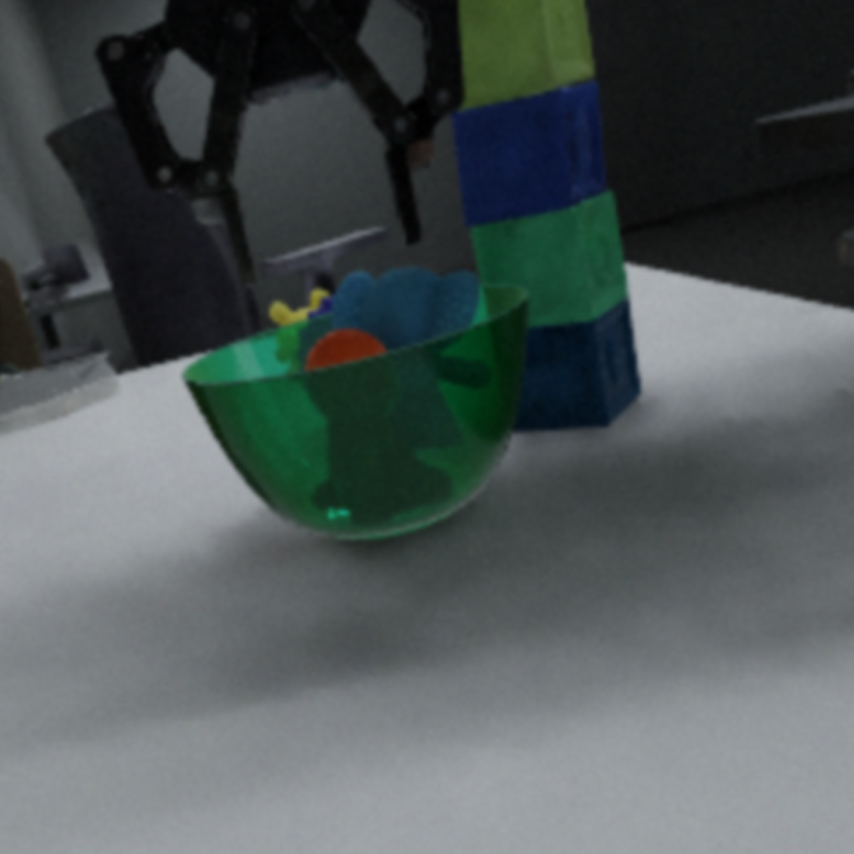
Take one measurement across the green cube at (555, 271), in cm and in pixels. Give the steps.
Actual size ≈ 5.3 cm
Edges: (540, 214), (569, 321)
Apparent size = √((569 - 540)² + (321 - 214)²) = 111 px
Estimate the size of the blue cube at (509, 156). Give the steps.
Actual size ≈ 7.2 cm
Edges: (458, 165), (601, 142)
Apparent size = √((601 - 458)² + (165 - 142)²) = 145 px
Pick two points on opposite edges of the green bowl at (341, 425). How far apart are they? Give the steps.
Actual size ≈ 12.2 cm
Edges: (224, 449), (521, 394)
Apparent size = √((521 - 224)² + (449 - 394)²) = 302 px
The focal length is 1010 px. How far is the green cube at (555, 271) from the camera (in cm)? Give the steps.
Depth = focal length · actual size / apparent size = 1010 · 5.3 / 111 = 48.2 cm
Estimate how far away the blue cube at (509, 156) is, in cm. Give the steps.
Depth = focal length · actual size / apparent size = 1010 · 7.2 / 145 = 50.2 cm
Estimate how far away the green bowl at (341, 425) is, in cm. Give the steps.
Depth = focal length · actual size / apparent size = 1010 · 12.2 / 302 = 40.8 cm
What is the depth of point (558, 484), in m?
0.445
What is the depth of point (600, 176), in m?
0.504
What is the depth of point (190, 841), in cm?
26.0
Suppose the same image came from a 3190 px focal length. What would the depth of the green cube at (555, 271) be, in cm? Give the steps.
Depth = focal length · actual size / apparent size = 3190 · 5.3 / 111 = 152.3 cm
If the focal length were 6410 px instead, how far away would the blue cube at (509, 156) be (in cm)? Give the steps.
Depth = focal length · actual size / apparent size = 6410 · 7.2 / 145 = 318.3 cm
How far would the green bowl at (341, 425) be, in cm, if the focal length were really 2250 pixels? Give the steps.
Depth = focal length · actual size / apparent size = 2250 · 12.2 / 302 = 90.9 cm
